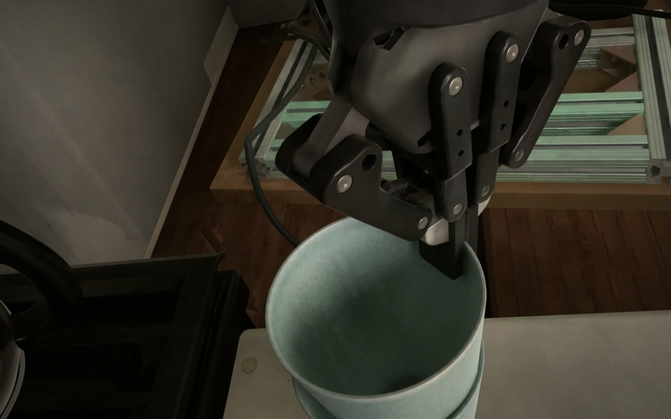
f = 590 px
At what distance from the camera does pixel (40, 3) appear?
149.9 cm
Calculate the distance from pixel (40, 3) to the stove grates seen at (191, 327).
139.8 cm
Say whether pixel (163, 169) sits closer to the lens than the stove grates seen at (191, 327) does.
No
Could you work out the distance between pixel (61, 168) and pixel (512, 134)?
150.8 cm
Does the gap between the lens and pixel (512, 134) exceed 30 cm?
No
Does pixel (171, 109) fall at a range of less than 400 cm from the camera?
Yes
Of pixel (664, 408) and pixel (332, 265), which has the smaller depth?
Pixel (332, 265)
What's the range from the camera to pixel (61, 168)?
152.2 cm
